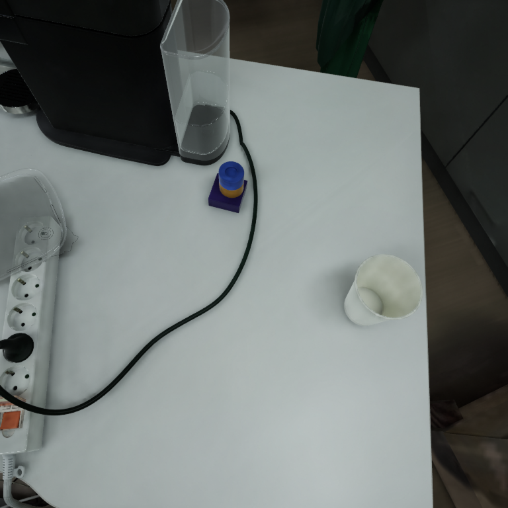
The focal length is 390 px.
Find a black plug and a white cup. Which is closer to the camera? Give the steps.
Black plug: at (12, 345), depth ≈ 47.9 cm
White cup: at (372, 296), depth ≈ 60.4 cm
Depths: 47.9 < 60.4
Closer to the camera: black plug
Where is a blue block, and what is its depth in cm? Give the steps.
Pixel: (227, 179)
Opposite edges: (231, 161), (231, 190)
Size in pixels = 190 − 161 = 29 px
Physical size ≈ 4.5 cm
Depth = focal length × physical size ÷ size in pixels = 390 × 4.5 ÷ 29 = 60.5 cm
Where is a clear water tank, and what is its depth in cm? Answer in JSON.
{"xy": [204, 81], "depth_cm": 51.3}
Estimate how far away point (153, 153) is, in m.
0.676
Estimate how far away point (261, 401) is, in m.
0.542
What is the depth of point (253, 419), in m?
0.533
